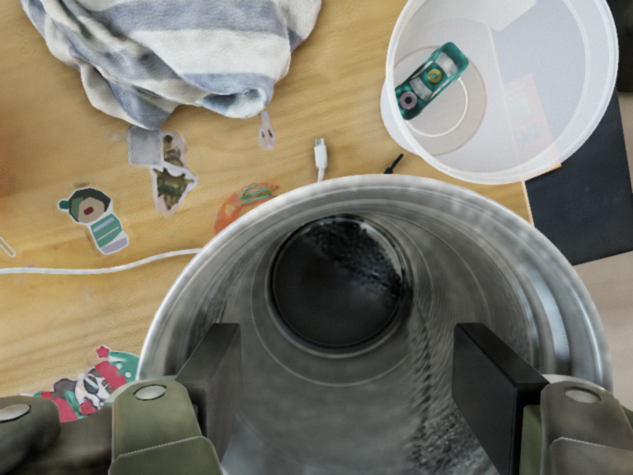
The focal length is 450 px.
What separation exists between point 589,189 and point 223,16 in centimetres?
85.2

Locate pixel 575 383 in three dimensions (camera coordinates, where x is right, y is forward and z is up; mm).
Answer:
(45, 78, -25)

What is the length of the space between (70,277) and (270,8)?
27.7 centimetres

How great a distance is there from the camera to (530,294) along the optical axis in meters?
0.10

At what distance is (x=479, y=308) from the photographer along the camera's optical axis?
5.27 inches

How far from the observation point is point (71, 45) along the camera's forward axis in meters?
0.32

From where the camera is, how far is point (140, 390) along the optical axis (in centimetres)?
7.5

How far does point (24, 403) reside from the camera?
7.1 centimetres

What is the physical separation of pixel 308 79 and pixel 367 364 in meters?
0.25

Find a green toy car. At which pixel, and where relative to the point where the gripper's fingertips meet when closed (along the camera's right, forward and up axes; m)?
[418, 93], offset (0.069, 0.220, 0.142)

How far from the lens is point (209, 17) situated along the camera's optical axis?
297 mm

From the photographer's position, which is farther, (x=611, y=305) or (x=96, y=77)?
(x=611, y=305)

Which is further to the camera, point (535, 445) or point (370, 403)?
point (370, 403)

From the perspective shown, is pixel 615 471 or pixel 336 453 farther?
pixel 336 453

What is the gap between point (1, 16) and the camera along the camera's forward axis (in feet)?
1.17

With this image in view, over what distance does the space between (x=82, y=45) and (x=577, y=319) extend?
13.08 inches

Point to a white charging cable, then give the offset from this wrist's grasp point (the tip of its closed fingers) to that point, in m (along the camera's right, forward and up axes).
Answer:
(3, 272), offset (-0.228, 0.192, 0.008)

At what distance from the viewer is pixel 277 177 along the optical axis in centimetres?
37.5

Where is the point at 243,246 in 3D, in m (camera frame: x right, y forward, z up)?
(-0.016, 0.102, -0.002)
